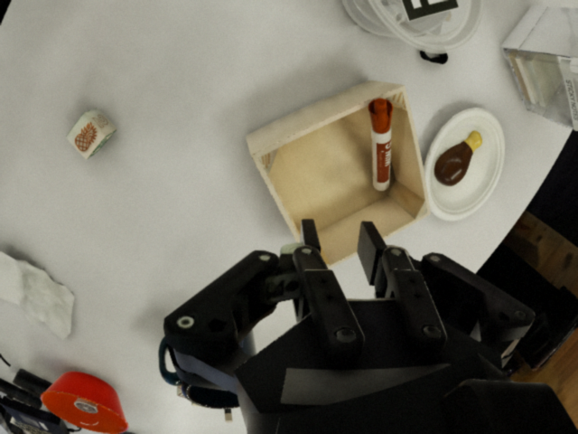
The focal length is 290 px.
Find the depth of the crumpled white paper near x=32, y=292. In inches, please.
10.0
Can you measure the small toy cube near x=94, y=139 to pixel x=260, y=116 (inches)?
5.8
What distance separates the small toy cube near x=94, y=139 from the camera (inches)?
7.7
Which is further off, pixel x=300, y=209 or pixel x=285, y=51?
pixel x=300, y=209
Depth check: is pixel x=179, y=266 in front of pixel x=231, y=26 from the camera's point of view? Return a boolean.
false
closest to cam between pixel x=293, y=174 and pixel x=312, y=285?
pixel x=312, y=285
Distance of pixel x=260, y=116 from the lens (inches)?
9.8
